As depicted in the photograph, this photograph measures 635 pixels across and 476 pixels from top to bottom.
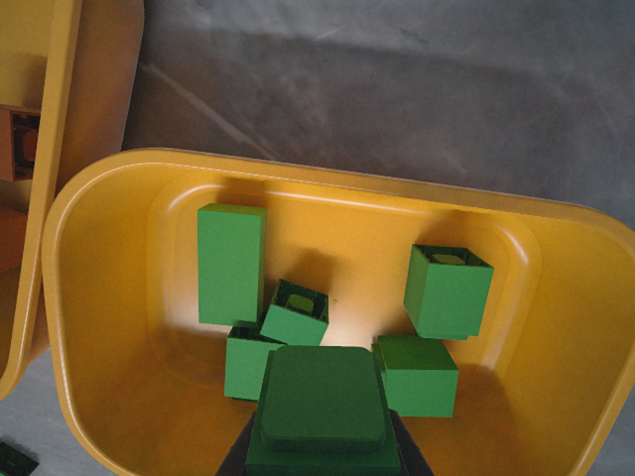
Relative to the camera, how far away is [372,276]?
0.622 feet

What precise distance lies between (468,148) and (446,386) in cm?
13.0

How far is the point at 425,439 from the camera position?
0.19m

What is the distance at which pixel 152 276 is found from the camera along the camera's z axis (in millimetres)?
188

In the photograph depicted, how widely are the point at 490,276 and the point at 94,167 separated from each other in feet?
0.57

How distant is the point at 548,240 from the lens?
0.17 meters

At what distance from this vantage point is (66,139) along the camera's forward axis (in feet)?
0.40

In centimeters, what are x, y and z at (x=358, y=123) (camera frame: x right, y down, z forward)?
(2.2, -6.1, 16.9)

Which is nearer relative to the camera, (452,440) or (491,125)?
(491,125)

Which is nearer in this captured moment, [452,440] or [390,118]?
[390,118]

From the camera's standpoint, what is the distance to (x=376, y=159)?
174 mm

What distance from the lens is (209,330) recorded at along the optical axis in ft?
0.67

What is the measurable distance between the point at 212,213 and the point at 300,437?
0.384 ft

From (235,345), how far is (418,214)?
123 mm

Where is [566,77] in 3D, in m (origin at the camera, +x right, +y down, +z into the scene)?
(0.126, -0.081, 0.160)

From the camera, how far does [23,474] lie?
0.24 m

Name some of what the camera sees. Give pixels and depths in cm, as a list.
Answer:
- long green toy brick (233, 287): 16.9 cm
- small green toy brick (289, 317): 16.3 cm

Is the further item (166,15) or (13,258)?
(13,258)
